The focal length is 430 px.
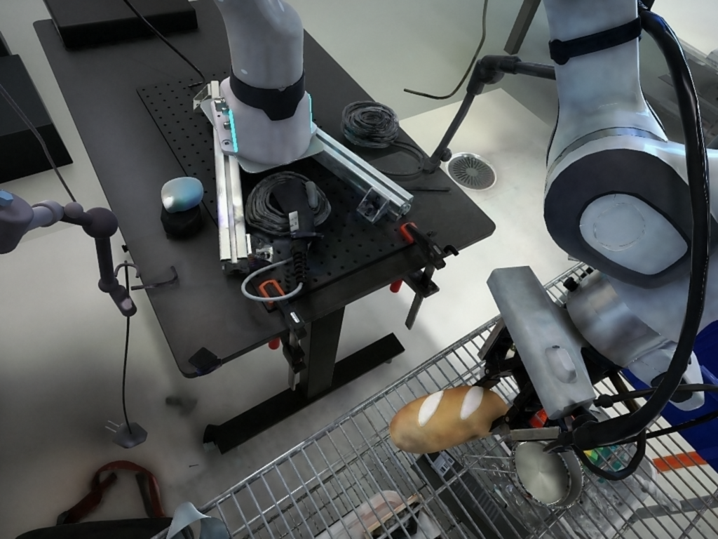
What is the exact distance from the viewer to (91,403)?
124.4 cm

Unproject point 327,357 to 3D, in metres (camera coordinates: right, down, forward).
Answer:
(-0.080, 0.221, 1.081)

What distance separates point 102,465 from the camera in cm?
116.0

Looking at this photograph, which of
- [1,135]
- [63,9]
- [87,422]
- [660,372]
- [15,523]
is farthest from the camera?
[1,135]

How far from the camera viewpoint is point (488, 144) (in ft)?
7.224

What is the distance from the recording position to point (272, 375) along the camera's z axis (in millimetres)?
1363

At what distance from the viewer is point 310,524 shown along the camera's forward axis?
1.147 metres

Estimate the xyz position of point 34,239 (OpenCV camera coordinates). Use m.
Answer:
(-1.149, -0.106, 1.528)

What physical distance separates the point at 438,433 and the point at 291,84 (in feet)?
1.785

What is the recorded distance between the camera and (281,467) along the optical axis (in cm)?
121.7

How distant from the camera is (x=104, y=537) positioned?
3.257ft

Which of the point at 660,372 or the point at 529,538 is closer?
the point at 660,372

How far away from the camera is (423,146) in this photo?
2121 mm

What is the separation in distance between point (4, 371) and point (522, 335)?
1.503 metres

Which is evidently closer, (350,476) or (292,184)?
(292,184)

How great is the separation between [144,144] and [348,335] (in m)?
0.886

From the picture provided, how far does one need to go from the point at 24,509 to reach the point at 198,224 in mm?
960
